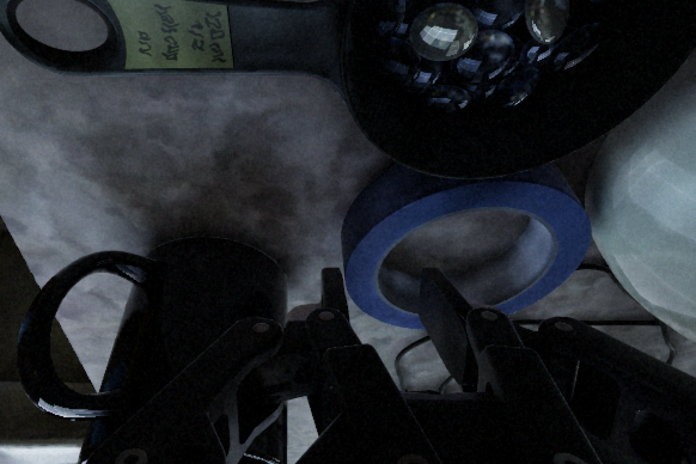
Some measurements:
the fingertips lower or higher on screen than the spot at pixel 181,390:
higher
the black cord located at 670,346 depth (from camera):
299 mm
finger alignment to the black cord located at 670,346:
right 228 mm, then down 95 mm
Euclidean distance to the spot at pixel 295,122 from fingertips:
73 mm
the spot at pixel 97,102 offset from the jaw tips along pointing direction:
7 mm
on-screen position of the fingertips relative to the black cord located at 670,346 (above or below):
above
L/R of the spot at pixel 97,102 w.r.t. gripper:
left
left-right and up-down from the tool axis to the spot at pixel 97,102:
left 103 mm, then up 71 mm
